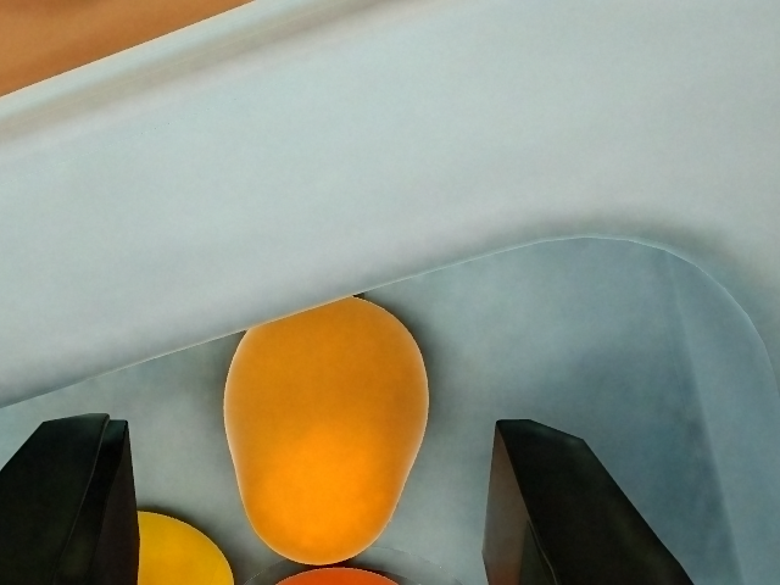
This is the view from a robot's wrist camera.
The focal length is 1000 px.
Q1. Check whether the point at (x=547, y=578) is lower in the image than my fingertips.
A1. Yes.

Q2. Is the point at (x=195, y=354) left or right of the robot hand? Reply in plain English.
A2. Going by the photo, left.

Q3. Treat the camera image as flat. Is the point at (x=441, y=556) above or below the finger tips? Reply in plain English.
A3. In the camera image, the point at (x=441, y=556) is below the finger tips.

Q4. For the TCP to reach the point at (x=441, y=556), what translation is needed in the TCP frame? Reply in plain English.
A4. It needs 2.3 centimetres to the right, 3.7 centimetres down and 2.6 centimetres forward.

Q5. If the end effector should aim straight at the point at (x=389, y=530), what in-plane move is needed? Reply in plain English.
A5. Translate 1.3 centimetres to the right and 3.2 centimetres down.

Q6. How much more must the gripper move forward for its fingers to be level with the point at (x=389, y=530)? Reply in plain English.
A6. The point at (x=389, y=530): 2.6 centimetres.

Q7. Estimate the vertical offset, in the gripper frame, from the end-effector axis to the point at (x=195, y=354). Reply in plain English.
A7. 0.5 centimetres up in the tool frame.

